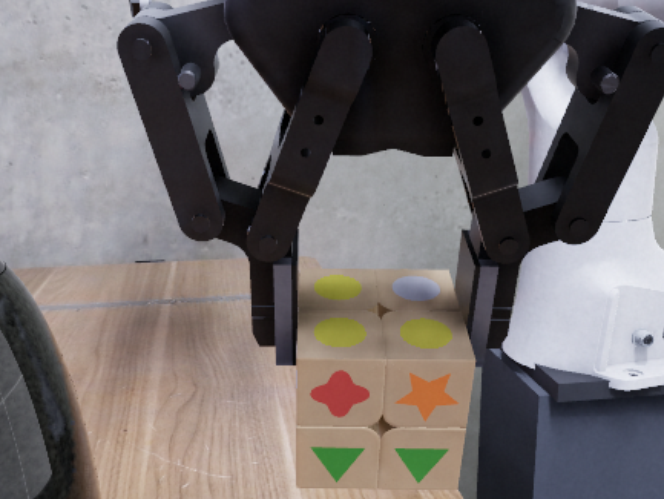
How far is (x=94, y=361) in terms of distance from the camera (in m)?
0.761

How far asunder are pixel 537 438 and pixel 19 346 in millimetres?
507

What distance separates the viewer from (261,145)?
46.06 inches

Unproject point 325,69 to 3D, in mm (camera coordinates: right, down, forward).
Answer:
(-2, -41, 178)

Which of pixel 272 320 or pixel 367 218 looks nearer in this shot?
pixel 272 320

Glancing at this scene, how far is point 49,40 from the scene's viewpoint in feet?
3.565

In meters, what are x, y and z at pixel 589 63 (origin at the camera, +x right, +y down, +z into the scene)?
(0.064, -0.046, 0.194)

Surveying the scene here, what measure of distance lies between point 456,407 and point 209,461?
38.4 cm

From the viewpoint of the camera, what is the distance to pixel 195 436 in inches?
23.69

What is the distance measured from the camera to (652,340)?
68.7 centimetres

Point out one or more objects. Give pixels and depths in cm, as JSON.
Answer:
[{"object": "wooden puzzle cube", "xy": [350, 369], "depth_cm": 21.1}]

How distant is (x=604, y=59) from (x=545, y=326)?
0.545 metres

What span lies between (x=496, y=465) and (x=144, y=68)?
2.299 ft

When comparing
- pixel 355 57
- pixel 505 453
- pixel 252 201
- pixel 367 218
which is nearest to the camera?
pixel 355 57

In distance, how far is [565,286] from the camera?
69.6cm

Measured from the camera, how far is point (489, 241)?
8.24 inches

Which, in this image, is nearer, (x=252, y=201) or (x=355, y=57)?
(x=355, y=57)

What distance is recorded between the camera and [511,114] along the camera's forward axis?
122.5 centimetres
